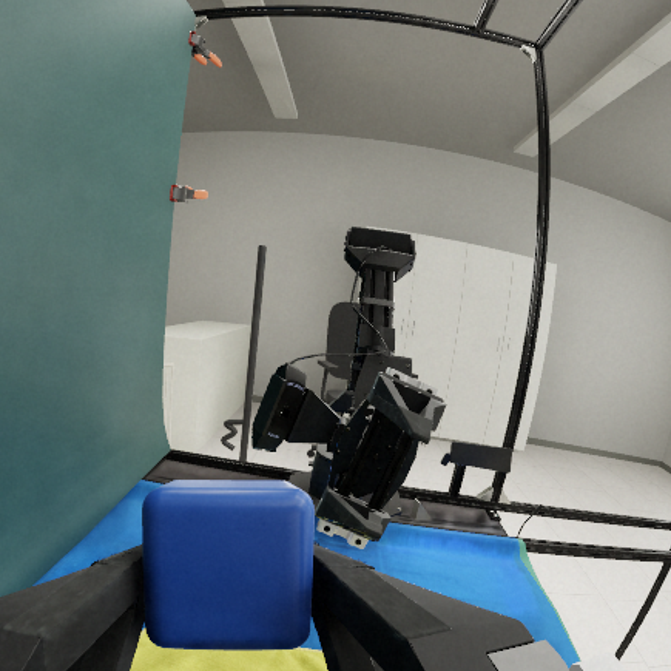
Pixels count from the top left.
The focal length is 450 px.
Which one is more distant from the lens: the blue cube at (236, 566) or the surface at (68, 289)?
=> the surface at (68, 289)
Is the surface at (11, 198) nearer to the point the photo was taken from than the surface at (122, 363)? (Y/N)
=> Y
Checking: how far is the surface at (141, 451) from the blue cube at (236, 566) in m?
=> 0.749m
